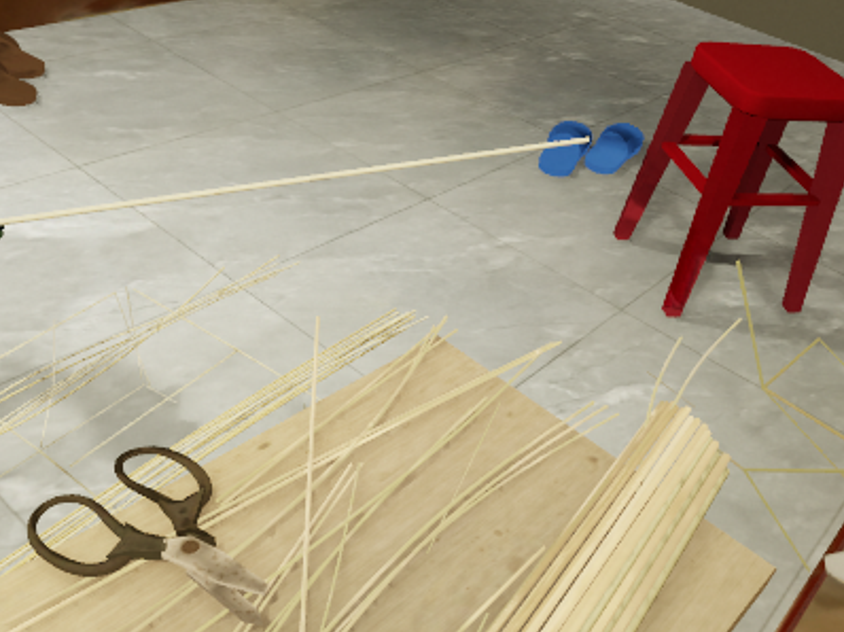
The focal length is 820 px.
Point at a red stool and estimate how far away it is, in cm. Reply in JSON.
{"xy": [794, 81], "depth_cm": 142.5}
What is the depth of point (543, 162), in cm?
199.8
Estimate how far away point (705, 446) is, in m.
0.670
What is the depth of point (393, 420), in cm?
65.6
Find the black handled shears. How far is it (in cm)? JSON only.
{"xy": [202, 558], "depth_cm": 52.1}
